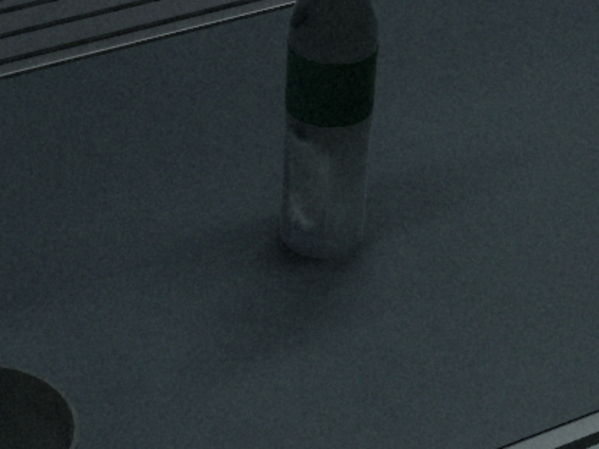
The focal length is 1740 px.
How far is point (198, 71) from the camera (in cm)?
106.3
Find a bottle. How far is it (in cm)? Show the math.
Position in the image: (326, 72)
Edge pixels: (285, 88), (375, 95)
Size in the image = √((375 − 285)² + (95 − 88)²) = 90 px
Actual size ≈ 4.4 cm
Depth = focal length × actual size ÷ size in the image = 1740 × 4.4 ÷ 90 = 85.1 cm
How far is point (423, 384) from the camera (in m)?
0.821
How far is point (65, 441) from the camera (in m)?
0.685
